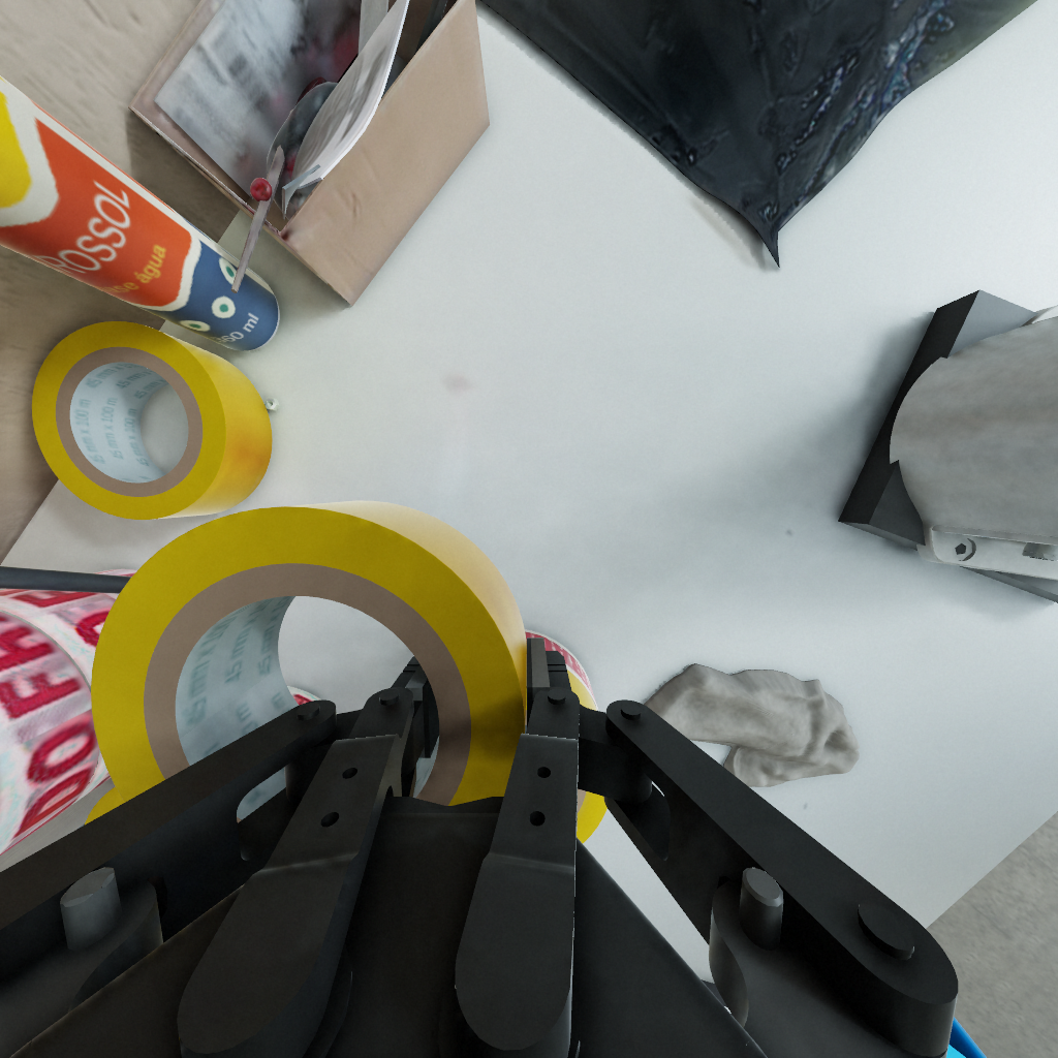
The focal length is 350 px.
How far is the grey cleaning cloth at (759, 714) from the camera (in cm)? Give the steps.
Actual size: about 14.5 cm
Opposite edges: (694, 663), (834, 773)
Size in pixels = sqrt((834 - 694)^2 + (773 - 663)^2) = 178 px
Depth = focal length * actual size / size in pixels = 350 * 14.5 / 178 = 28.5 cm
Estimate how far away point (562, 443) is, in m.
0.276
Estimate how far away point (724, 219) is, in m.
0.257
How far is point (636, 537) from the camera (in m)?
0.285
